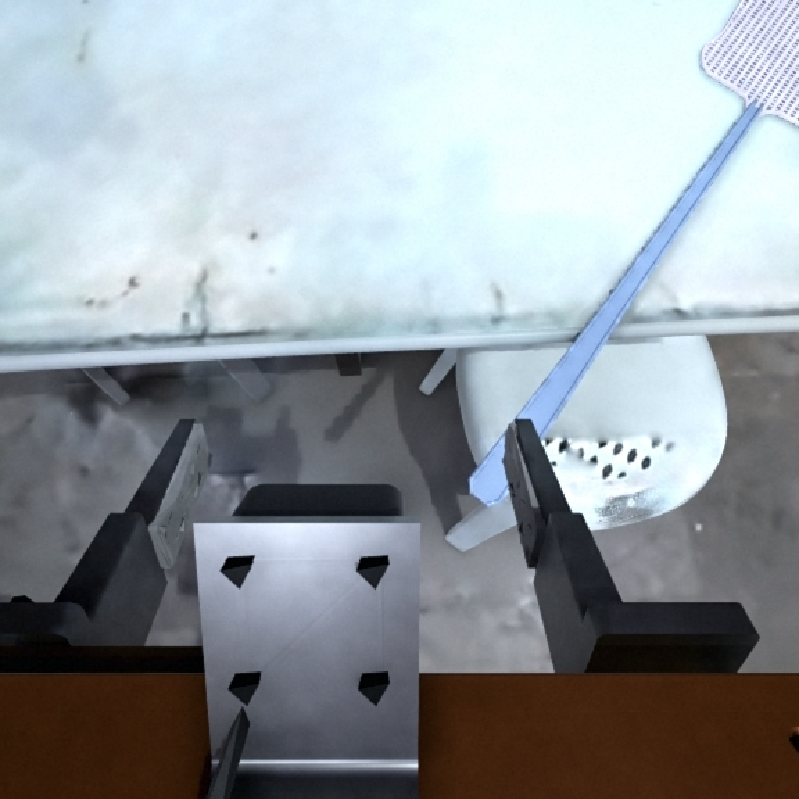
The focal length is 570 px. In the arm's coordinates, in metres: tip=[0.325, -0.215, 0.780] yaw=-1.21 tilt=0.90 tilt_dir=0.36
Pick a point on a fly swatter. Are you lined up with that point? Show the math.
Fly swatter: pixel (591, 341)
Spot straight below the gripper: (385, 534)
Gap right in the picture ≈ 0.133 m
Gap up in the picture ≈ 0.094 m
Picture right, in the arm's axes = (cos(yaw), sin(yaw)) = (cos(-1.21), sin(-1.21)) = (0.353, -0.936)
Picture up, in the arm's axes = (-sin(yaw), cos(yaw)) = (0.936, 0.353)
Move = gap right × picture right + gap up × picture up = 0.133 × (0.353, -0.936) + 0.094 × (0.936, 0.353) = (0.135, -0.091) m
Goal = tip + move = (0.325, -0.215) + (0.135, -0.091) = (0.460, -0.306) m
Length of the move = √(0.135² + (-0.091)²) = 0.163 m
Lined up (within 0.02 m)? 0.163 ≥ 0.02, so no
